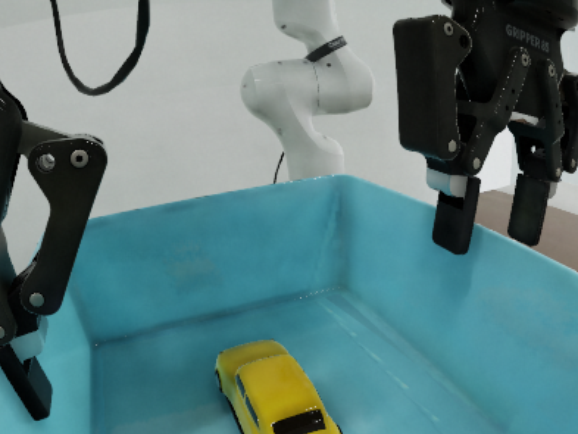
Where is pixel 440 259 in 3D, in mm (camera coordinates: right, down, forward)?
(93, 23, 250)

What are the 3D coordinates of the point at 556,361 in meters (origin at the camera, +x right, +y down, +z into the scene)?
(0.132, 0.060, 0.169)

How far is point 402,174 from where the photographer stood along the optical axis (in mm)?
1711

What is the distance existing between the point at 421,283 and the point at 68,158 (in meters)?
0.226

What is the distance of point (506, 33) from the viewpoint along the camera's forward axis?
171 mm

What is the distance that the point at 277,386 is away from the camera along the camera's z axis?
0.195 metres

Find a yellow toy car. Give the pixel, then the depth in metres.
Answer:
(294, 425), 0.177 metres

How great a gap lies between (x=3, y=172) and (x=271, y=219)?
234 mm

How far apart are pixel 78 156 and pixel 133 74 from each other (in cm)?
104.3

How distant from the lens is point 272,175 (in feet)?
4.420

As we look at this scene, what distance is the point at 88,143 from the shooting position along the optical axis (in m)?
0.111

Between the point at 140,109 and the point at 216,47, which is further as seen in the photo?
the point at 216,47

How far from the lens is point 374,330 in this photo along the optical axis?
0.301 metres

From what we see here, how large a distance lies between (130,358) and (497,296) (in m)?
0.242

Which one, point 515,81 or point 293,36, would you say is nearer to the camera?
point 515,81

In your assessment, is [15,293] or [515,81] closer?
[15,293]

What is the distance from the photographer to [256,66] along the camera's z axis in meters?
0.722

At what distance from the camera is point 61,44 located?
244 mm
